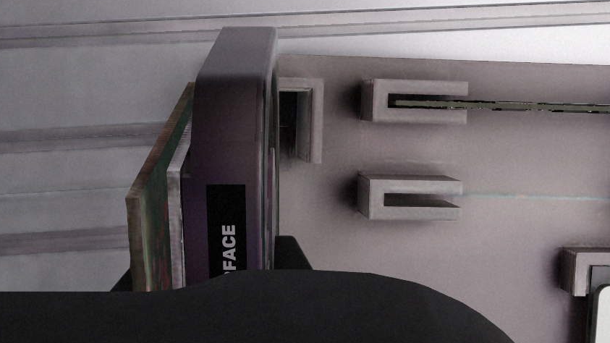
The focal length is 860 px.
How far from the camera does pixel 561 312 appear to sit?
1.147 feet

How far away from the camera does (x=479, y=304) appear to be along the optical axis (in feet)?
1.134

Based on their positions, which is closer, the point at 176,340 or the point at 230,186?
the point at 176,340

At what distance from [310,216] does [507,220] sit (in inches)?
3.13

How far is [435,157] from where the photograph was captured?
339 mm

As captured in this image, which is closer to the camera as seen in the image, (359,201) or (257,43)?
(257,43)

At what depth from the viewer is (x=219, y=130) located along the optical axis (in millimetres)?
103

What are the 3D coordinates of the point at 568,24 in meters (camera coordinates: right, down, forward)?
(0.107, -0.059, 0.348)

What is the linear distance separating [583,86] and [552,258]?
0.230 feet

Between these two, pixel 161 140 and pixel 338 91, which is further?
pixel 338 91

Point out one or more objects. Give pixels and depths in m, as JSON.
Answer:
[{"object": "gpu", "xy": [215, 174], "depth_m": 0.102}, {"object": "ram stick", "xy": [549, 106], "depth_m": 0.310}]

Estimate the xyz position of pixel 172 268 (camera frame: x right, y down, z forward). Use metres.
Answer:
(-0.016, 0.012, 0.106)

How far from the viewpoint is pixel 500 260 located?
345mm

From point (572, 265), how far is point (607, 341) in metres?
0.033

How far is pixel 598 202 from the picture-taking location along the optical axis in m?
0.347

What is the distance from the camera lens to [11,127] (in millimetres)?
327

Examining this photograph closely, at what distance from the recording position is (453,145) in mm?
339

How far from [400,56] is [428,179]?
0.182ft
